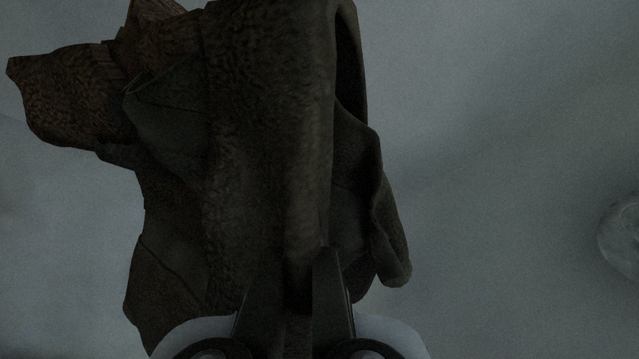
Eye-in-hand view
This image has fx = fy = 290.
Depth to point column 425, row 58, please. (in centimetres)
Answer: Approximately 66.8 cm.
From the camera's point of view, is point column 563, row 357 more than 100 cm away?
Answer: Nope.
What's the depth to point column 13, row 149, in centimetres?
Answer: Approximately 98.1 cm.
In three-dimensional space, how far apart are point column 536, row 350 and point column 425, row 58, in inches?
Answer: Approximately 25.3 in.
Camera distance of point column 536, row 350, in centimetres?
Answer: Approximately 55.8 cm.
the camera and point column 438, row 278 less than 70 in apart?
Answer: Yep.
